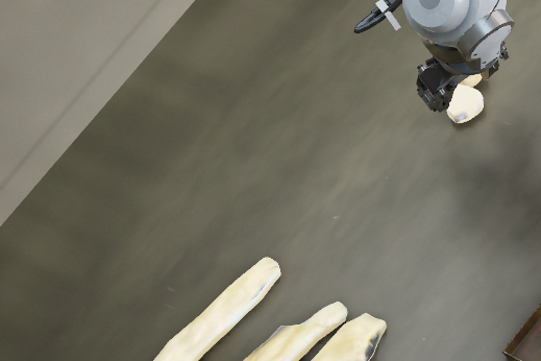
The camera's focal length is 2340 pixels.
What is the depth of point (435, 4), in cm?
216.2
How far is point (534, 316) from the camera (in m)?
2.347
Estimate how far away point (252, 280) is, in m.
2.497
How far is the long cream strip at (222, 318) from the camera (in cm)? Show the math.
Actual span ≈ 3.5 cm
Edges: (209, 305), (231, 328)
Apparent span = √((231 - 209)² + (328 - 305)²) = 32 px
Depth = focal length × actual span / apparent span = 2340 × 3.5 / 32 = 255.9 cm
